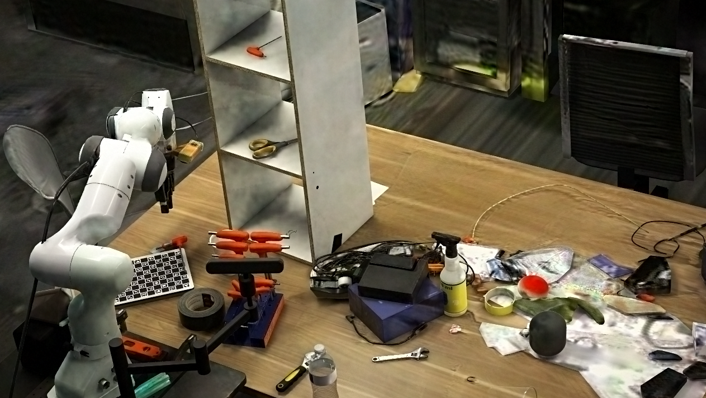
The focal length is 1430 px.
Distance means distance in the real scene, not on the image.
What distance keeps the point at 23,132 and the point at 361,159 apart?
42.79 inches

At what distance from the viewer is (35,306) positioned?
11.869 ft

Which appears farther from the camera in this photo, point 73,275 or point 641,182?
point 641,182

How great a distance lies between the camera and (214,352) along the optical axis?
12.491 ft

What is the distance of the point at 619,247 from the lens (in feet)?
13.267

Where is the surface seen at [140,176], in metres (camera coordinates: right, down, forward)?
(-0.521, -0.055, 3.514)

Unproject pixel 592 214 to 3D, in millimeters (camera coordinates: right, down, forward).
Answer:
(700, 44, 4180)

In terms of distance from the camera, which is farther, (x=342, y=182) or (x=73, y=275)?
(x=342, y=182)

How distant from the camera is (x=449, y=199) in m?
4.296

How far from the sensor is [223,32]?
3903mm

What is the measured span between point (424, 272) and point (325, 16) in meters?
0.730

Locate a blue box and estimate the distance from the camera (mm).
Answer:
(394, 317), 3756 mm

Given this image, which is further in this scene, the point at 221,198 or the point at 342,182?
the point at 221,198

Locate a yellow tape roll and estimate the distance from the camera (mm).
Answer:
(501, 310), 3830 mm

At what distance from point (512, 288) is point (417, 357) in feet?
1.260

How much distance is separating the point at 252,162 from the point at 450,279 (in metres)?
0.654

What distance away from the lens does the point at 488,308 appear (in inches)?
151.43

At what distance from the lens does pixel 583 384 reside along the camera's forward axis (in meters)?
3.599

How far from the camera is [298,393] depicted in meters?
3.653
